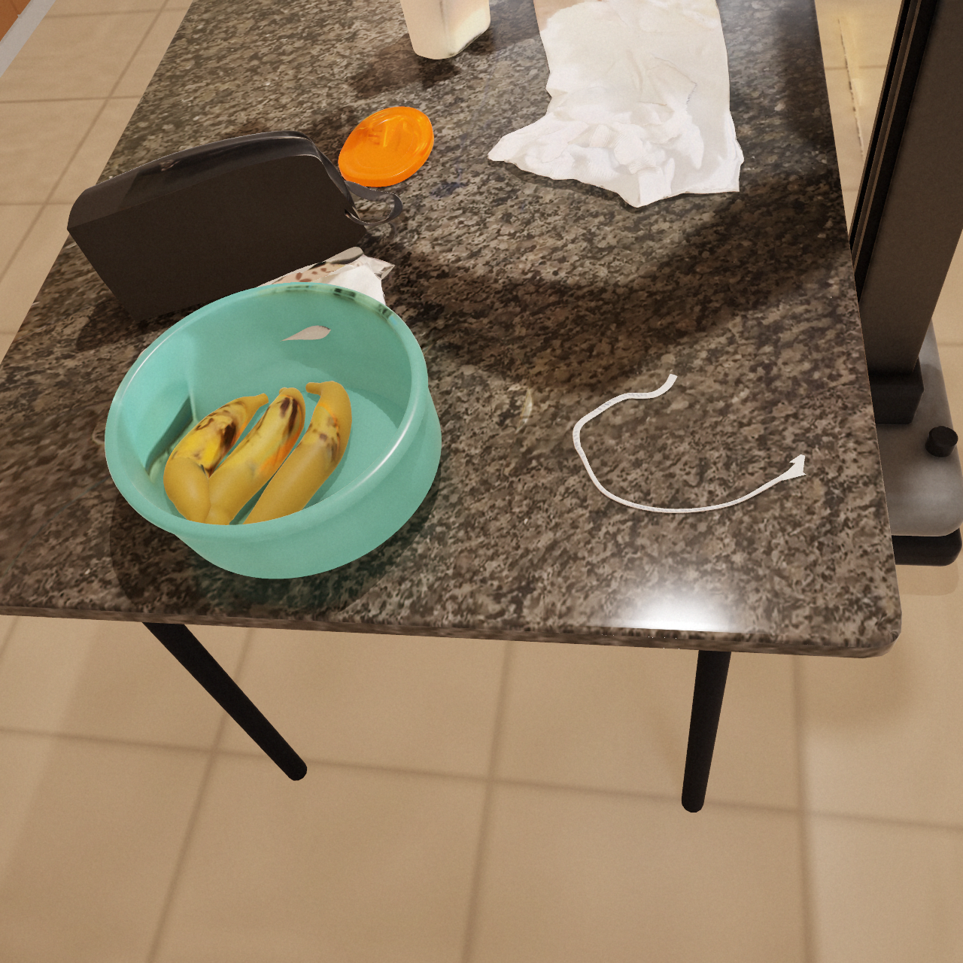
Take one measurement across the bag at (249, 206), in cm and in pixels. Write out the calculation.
True span: about 24.9 cm
Endpoints: (91, 264), (340, 174)
Span in pixels = sqrt((340 - 91)^2 + (264 - 174)^2) = 265 px
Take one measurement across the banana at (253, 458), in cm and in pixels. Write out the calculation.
True span: about 3.8 cm
Endpoints: (237, 445), (273, 474)
Span in pixels = sqrt((273 - 237)^2 + (474 - 445)^2) = 46 px
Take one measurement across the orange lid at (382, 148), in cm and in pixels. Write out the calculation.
True span: about 11.1 cm
Endpoints: (338, 163), (433, 132)
Span in pixels = sqrt((433 - 338)^2 + (163 - 132)^2) = 100 px
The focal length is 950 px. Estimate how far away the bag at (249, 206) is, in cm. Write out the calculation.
Depth = focal length * true span / span in pixels = 950 * 24.9 / 265 = 89.3 cm
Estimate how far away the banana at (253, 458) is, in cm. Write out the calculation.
Depth = focal length * true span / span in pixels = 950 * 3.8 / 46 = 78.5 cm
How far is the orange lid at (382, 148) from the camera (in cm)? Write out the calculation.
Depth = focal length * true span / span in pixels = 950 * 11.1 / 100 = 105.5 cm
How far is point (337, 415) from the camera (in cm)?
80.8
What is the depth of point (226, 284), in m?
0.95
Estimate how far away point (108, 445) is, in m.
0.75
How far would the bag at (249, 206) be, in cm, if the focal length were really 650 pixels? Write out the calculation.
Depth = focal length * true span / span in pixels = 650 * 24.9 / 265 = 61.1 cm
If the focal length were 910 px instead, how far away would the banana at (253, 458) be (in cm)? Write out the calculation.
Depth = focal length * true span / span in pixels = 910 * 3.8 / 46 = 75.2 cm
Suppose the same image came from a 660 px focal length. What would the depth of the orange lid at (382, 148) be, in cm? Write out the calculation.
Depth = focal length * true span / span in pixels = 660 * 11.1 / 100 = 73.3 cm
